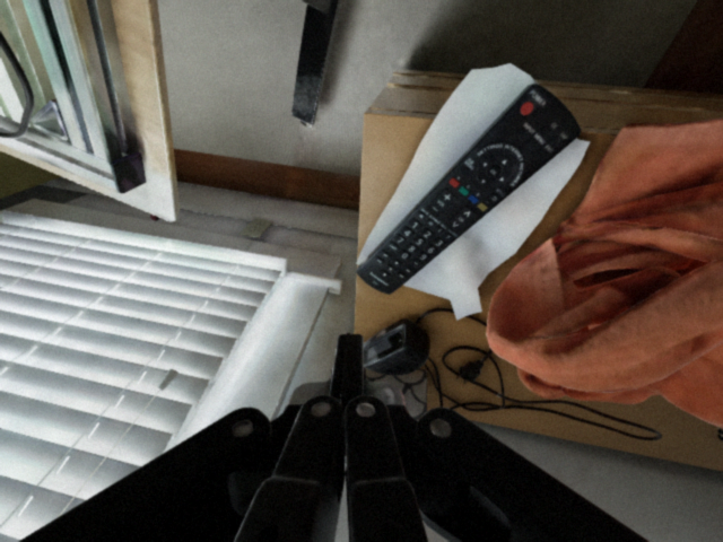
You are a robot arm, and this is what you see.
Judge whether the black power cord seen at (476,367) lies more than 80 centimeters away from the camera.
No
Judge whether the spot at pixel (616,443) lies more than 100 centimeters away from the camera.
No
Judge whether the black remote seen at (537,138) lies more than 24 centimeters away from the camera.
No
Judge whether the spot at pixel (550,99) lies more than 9 centimeters away from the camera.
Yes
Judge whether the spot at pixel (75,131) lies more than 17 centimeters away from the camera.
Yes
Judge whether the spot at pixel (278,28) lies more than 200 centimeters away from the camera.
No
Find the distance between the spot at pixel (710,122) and the camera. (in cm)
About 17.4 centimeters
